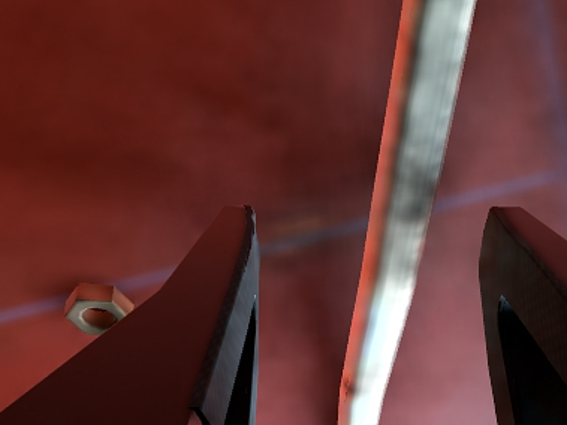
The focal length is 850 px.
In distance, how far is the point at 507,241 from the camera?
0.11 m

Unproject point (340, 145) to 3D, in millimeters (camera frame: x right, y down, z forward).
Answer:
(9, -10, 129)

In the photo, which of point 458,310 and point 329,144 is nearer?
point 329,144

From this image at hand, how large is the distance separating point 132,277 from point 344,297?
0.127 feet

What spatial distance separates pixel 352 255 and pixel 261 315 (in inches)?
0.93

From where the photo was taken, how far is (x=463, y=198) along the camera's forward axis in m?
0.14

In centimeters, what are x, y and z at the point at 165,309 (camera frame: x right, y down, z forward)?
(-1.2, 1.0, 9.0)

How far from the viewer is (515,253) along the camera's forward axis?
0.364 feet

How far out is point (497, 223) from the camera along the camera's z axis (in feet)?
0.40

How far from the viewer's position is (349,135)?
128 mm

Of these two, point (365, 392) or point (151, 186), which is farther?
point (365, 392)

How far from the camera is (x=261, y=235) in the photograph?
0.472ft

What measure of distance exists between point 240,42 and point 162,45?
0.01 meters

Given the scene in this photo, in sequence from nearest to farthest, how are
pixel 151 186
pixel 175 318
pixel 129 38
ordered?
pixel 175 318 → pixel 129 38 → pixel 151 186

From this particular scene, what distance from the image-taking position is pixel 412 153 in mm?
108

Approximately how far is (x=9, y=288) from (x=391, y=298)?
0.225 feet

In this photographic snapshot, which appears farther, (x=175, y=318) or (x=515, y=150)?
(x=515, y=150)

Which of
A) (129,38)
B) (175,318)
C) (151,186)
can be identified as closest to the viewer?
(175,318)

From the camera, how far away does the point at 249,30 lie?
114mm

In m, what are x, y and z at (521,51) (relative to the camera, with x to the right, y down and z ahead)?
(0.033, -0.022, 0.117)

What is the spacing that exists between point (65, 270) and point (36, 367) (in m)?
0.03

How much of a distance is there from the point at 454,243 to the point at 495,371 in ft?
0.10

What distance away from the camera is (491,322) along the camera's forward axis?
0.408 ft
